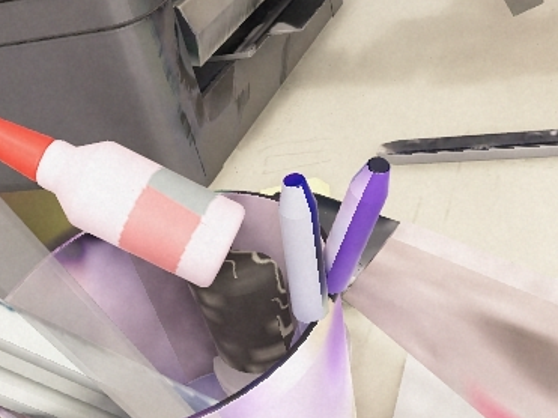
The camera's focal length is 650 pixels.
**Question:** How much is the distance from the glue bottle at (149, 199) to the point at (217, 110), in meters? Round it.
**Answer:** About 0.25 m.

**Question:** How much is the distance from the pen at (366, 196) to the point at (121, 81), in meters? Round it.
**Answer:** About 0.29 m.

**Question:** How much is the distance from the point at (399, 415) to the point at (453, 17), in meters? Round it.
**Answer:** About 0.43 m.

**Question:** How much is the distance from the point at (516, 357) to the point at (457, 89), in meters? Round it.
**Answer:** About 0.34 m.

